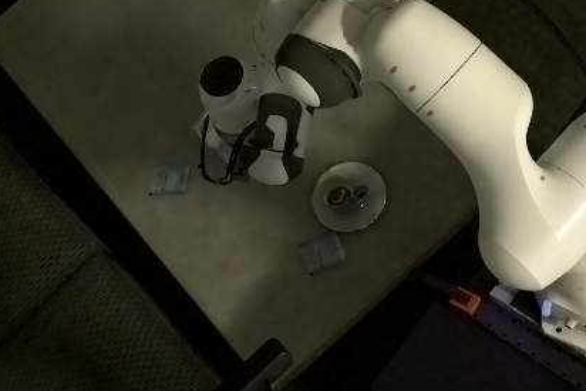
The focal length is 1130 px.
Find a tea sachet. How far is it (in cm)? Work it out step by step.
Position in the image: (319, 250)
Edge pixels: (302, 261), (341, 245)
Size in the image = √((341 − 302)² + (261 − 245)²) = 42 px
Actual size ≈ 7.8 cm
Depth = focal length × actual size / size in the image = 1130 × 7.8 / 42 = 209.9 cm
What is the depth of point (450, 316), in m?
1.681
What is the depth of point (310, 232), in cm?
213.6
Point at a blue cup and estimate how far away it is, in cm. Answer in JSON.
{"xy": [333, 189], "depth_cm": 211.2}
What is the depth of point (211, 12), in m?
2.388
